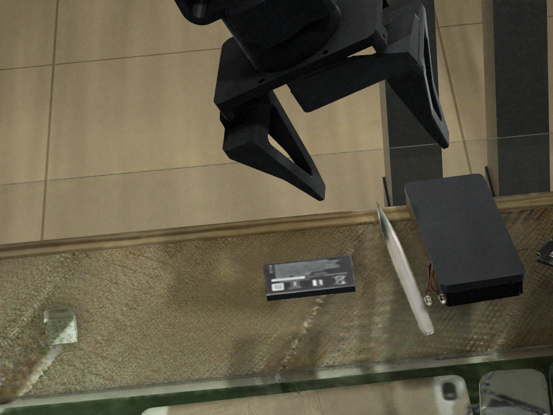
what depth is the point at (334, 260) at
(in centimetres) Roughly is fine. 135 cm
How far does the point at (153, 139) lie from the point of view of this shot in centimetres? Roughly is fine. 328 cm
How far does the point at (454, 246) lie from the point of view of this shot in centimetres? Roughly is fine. 133 cm
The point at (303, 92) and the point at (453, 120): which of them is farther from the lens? The point at (453, 120)
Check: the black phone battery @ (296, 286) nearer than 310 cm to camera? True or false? True
